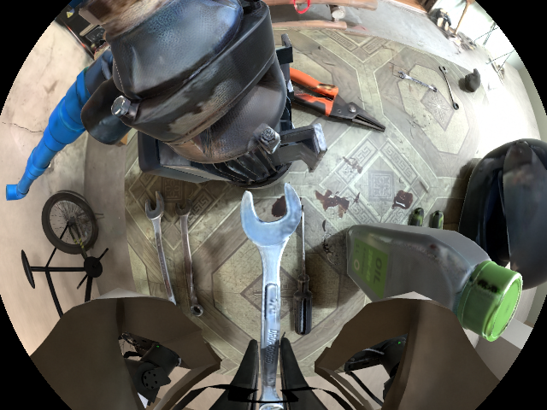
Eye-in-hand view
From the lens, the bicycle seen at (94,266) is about 92 cm away.
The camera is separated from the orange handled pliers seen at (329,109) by 28 cm.
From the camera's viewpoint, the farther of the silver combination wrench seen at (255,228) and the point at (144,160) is the point at (144,160).
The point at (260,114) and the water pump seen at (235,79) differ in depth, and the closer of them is the water pump seen at (235,79).
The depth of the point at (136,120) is 6 cm.
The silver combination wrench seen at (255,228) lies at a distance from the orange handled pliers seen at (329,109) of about 26 cm.
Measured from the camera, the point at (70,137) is 10 cm away.
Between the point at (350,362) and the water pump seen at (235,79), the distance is 42 cm.
